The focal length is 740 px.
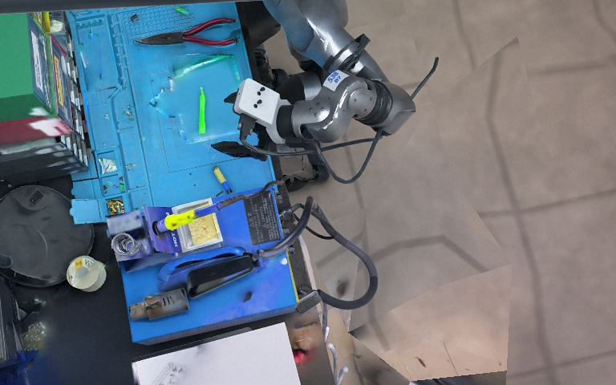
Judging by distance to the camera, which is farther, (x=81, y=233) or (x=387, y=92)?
(x=81, y=233)

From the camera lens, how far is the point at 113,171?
129.6 cm

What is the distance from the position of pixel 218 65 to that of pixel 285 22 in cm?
21.6

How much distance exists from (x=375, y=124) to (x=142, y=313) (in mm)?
442

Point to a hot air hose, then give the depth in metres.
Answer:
[327,297], 1.250 metres

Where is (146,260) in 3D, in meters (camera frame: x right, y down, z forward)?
(-0.244, 0.102, 1.122)

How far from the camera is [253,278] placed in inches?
44.70

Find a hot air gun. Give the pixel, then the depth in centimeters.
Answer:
(240, 265), 110.8 centimeters

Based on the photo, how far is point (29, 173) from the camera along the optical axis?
123.4cm

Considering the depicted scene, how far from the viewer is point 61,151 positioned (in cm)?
117.3

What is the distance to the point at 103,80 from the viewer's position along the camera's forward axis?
1337mm

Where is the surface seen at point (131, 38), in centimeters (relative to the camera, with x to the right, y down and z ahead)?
(-32.4, -28.1, 135.8)

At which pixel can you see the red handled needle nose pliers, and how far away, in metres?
(169, 37), 1.347 metres

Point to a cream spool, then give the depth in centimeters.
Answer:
(86,280), 120.4 centimeters

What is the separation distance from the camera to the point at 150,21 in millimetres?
1368

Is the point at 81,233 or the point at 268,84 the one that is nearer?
the point at 268,84

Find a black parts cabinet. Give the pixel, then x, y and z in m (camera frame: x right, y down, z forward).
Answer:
(42,158), at (-0.424, -0.054, 1.183)

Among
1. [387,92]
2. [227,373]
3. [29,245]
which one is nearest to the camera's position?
[227,373]

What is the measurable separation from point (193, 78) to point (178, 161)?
159 mm

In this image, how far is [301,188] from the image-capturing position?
2.173 meters

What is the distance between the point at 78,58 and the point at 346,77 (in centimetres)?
56.6

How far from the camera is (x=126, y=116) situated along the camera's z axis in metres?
1.324
